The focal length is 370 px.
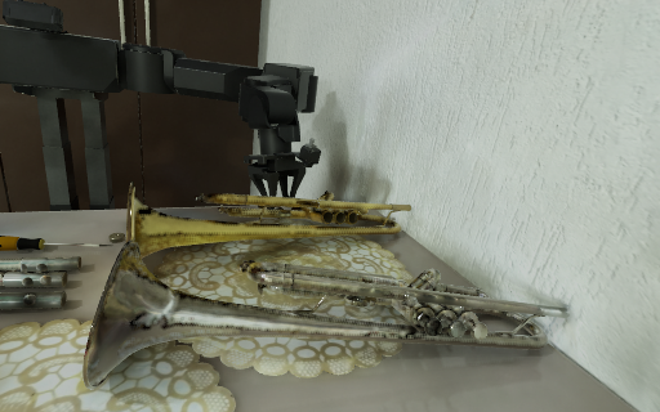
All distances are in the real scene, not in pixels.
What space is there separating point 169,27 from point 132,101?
1.008 ft

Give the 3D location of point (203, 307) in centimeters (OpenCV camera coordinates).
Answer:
(-11.2, 8.9, 32.9)

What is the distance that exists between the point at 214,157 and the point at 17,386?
54.33 inches

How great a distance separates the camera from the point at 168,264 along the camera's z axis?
0.505m

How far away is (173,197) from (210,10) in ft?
2.510

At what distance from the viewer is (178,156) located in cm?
155.7

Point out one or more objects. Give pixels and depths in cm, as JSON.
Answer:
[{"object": "silver trumpet", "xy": [155, 318], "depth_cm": 30.7}, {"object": "silver valve piston", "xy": [54, 278], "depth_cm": 42.5}, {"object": "gold trumpet", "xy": [164, 228], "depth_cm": 45.4}, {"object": "yellow handled screwdriver", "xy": [7, 245], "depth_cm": 47.9}]

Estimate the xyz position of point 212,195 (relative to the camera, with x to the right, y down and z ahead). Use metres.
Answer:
(-0.163, -0.015, 0.516)

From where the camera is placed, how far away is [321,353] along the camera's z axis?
0.388 meters

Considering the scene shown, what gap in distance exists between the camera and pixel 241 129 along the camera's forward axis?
1617 millimetres

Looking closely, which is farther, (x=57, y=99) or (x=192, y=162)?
(x=192, y=162)

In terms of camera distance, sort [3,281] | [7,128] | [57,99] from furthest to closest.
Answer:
[7,128]
[57,99]
[3,281]

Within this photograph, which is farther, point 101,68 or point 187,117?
point 187,117

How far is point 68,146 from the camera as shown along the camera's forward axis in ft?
3.407

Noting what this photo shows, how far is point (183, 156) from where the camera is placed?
1.565 metres

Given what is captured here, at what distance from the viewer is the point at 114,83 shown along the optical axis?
869mm

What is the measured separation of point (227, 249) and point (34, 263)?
0.758 feet

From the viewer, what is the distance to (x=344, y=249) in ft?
2.017
